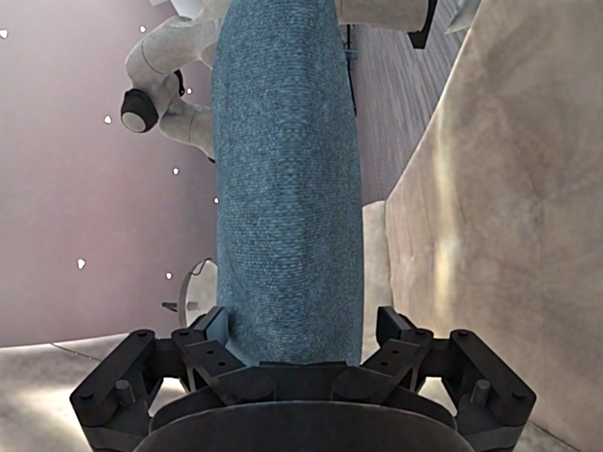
1. In the direction the gripper is pointing, how far off is the spot at (x=538, y=361)?
A) 2.5 centimeters B) 4.8 centimeters C) 9.3 centimeters D) 18.1 centimeters
B) 4.8 centimeters
2. Lining up with the spot at (x=538, y=361) — what's the left/right and up/down move for the gripper?
A) right: 26.3 centimeters, up: 9.9 centimeters B) left: 26.3 centimeters, down: 9.9 centimeters C) left: 26.3 centimeters, up: 9.9 centimeters D) right: 26.3 centimeters, down: 9.9 centimeters
D) right: 26.3 centimeters, down: 9.9 centimeters
3. Gripper needs to face the spot at (x=545, y=238). What's the shift across and up/down?
A) right: 25.5 centimeters, up: 3.9 centimeters B) right: 25.5 centimeters, down: 3.9 centimeters C) left: 25.5 centimeters, down: 3.9 centimeters D) left: 25.5 centimeters, up: 3.9 centimeters
A) right: 25.5 centimeters, up: 3.9 centimeters
4. Estimate the distance between the fingertips and the spot at (x=515, y=301).
A) 28.1 centimeters B) 13.5 centimeters C) 122.2 centimeters D) 58.6 centimeters
A) 28.1 centimeters
5. From the fingertips, how far forward (along the gripper axis) is the spot at (x=545, y=238)?
A) 10.8 centimeters B) 18.0 centimeters C) 6.4 centimeters D) 30.1 centimeters
C) 6.4 centimeters
